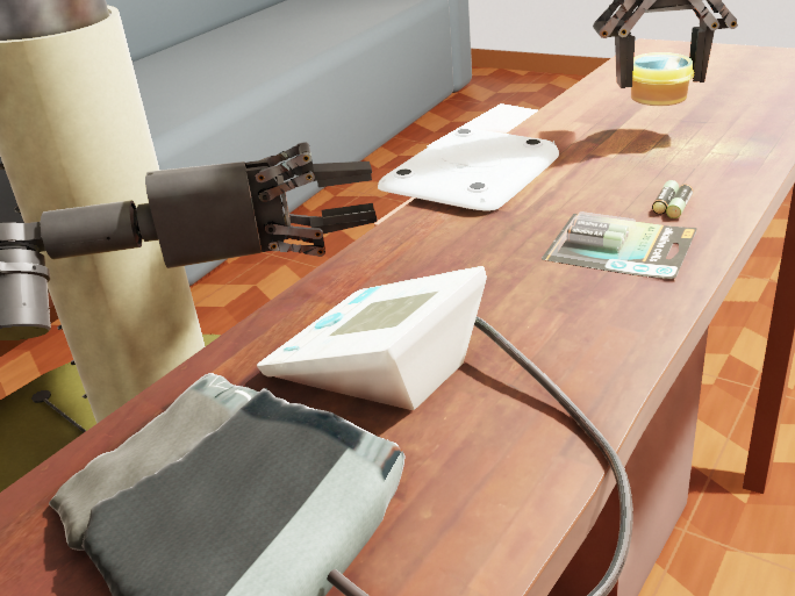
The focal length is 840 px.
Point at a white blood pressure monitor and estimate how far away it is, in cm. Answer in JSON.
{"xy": [428, 335], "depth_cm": 54.0}
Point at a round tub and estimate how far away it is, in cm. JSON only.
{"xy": [668, 90], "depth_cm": 89.1}
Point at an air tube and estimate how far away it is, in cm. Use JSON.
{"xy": [613, 459], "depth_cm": 50.2}
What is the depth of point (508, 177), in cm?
84.0
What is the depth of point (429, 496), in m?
0.49
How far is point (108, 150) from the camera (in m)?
0.89
